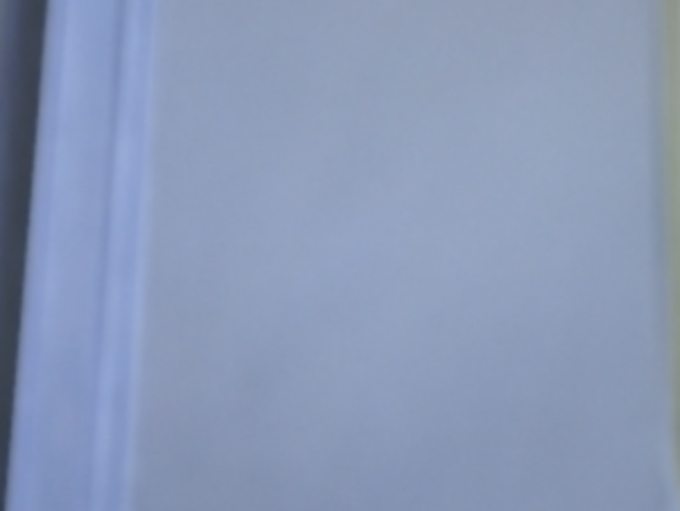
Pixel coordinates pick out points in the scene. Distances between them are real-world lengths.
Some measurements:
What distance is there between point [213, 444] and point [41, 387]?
1.8 centimetres.
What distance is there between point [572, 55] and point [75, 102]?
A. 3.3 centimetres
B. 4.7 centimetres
B
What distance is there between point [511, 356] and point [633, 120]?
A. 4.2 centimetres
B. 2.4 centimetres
B
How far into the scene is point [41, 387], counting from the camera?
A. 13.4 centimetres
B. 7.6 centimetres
A
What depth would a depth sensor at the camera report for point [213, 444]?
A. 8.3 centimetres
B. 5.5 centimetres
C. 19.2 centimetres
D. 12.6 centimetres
D
